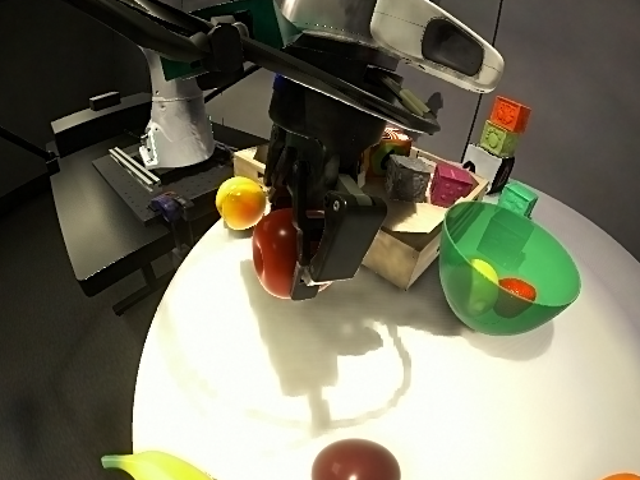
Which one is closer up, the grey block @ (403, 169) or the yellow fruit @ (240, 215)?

The yellow fruit, I think.

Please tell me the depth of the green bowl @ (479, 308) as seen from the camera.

About 20.4 cm from the camera.

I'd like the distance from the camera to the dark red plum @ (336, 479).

The camera is 11.0 cm from the dark red plum @ (336, 479).

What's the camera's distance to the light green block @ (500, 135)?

It's roughly 44.4 cm from the lens.

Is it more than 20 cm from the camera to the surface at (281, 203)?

Yes

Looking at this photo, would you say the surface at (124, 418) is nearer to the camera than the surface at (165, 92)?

No

